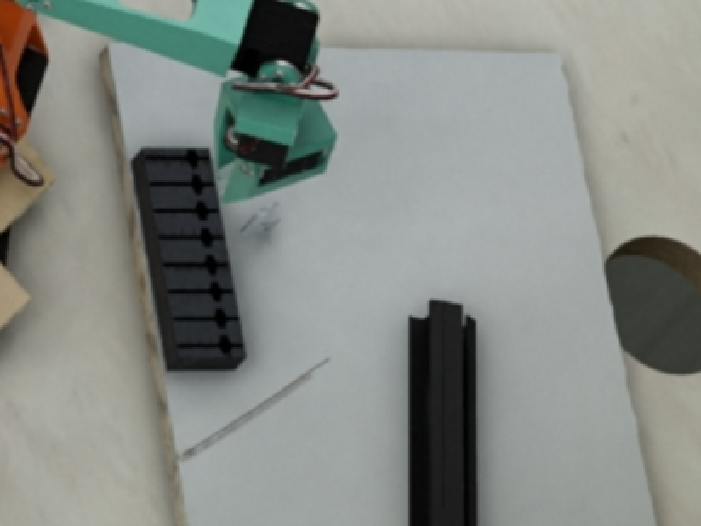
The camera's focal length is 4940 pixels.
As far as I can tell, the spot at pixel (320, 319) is 8.3 ft from the camera.
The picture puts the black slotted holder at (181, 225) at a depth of 8.2 ft.
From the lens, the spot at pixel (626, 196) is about 8.7 ft away.
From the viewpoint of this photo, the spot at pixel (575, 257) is 8.6 ft away.
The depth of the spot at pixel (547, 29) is 8.8 ft.
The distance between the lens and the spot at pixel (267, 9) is 7.6 ft.
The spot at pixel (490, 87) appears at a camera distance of 8.6 ft.
